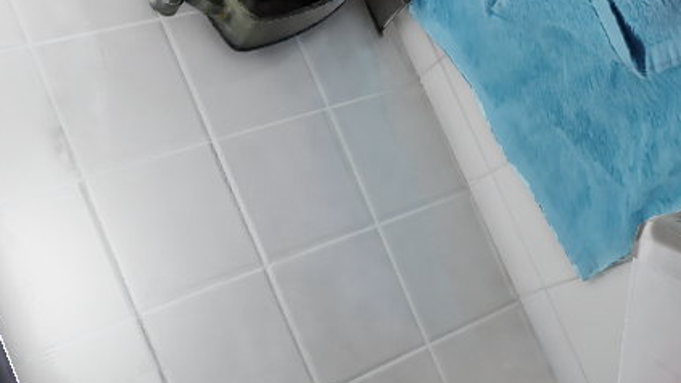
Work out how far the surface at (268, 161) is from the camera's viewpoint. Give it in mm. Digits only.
695
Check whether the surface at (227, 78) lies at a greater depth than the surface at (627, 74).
yes
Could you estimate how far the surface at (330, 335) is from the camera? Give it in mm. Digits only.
669
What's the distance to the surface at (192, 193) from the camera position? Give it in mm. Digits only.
654
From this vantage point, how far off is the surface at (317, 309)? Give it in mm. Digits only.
672
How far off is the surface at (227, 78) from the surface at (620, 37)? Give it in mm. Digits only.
302
